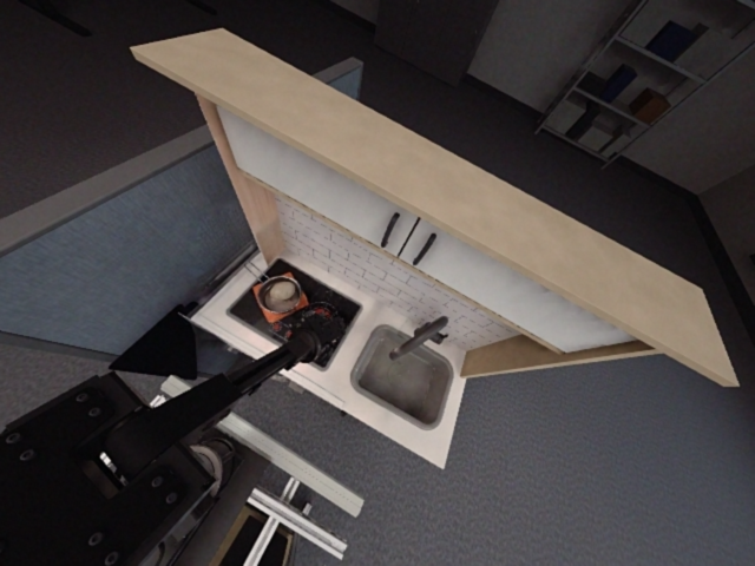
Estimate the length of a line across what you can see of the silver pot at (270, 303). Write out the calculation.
True span: about 8.3 cm
Edge pixels: (262, 307), (274, 277)
Span in pixels = sqrt((274 - 262)^2 + (307 - 277)^2) = 32 px
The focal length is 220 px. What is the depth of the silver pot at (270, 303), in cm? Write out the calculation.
Distance = focal length * true span / span in pixels = 220 * 8.3 / 32 = 57.1 cm
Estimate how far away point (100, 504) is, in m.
0.112
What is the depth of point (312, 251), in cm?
58.7
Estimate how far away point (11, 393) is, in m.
0.825
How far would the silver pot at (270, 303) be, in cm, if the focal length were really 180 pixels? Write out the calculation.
Distance = focal length * true span / span in pixels = 180 * 8.3 / 32 = 46.7 cm
